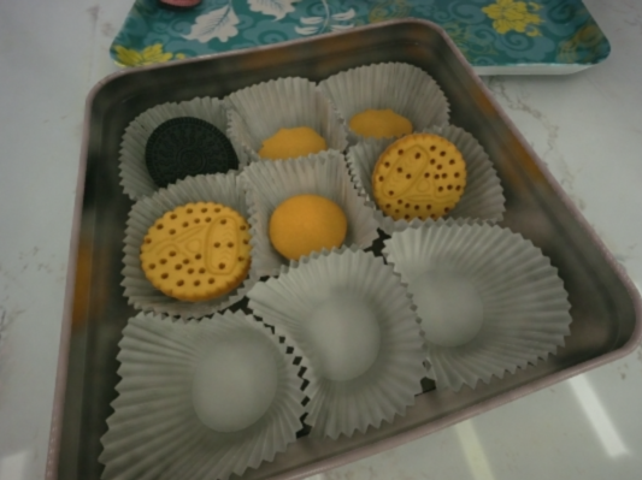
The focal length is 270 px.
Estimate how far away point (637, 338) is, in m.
0.08
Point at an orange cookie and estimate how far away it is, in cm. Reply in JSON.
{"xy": [183, 253], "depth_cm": 12.1}
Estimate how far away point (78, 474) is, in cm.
7.9
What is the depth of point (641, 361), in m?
0.13
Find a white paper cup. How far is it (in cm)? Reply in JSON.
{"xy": [183, 407], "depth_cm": 12.1}
